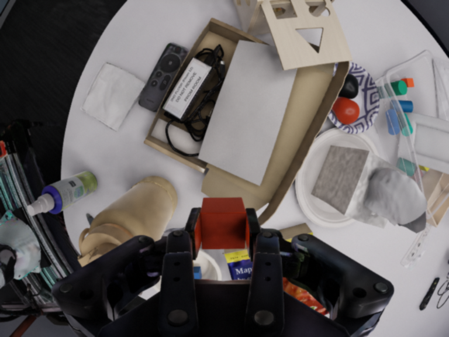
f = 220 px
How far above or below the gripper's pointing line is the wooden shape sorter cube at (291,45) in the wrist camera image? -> Up by 177 millimetres
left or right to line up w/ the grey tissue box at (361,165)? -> Right
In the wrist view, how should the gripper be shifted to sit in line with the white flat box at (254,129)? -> Right by 49 millimetres / up by 51 millimetres
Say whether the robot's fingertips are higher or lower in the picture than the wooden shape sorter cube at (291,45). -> Lower
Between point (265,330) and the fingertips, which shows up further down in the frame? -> Point (265,330)
